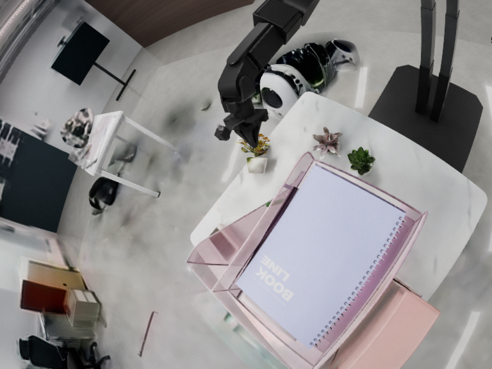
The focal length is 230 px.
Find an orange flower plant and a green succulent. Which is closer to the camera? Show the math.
Orange flower plant: pixel (259, 163), depth ≈ 70.5 cm
Green succulent: pixel (364, 166), depth ≈ 53.9 cm
Comparison: 53.9 < 70.5
Answer: green succulent
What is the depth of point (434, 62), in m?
1.174
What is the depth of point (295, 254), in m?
0.360
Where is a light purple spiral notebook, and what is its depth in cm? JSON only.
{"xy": [330, 224], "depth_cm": 34.8}
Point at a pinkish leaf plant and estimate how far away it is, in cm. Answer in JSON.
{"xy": [332, 142], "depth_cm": 59.7}
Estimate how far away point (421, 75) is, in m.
0.740
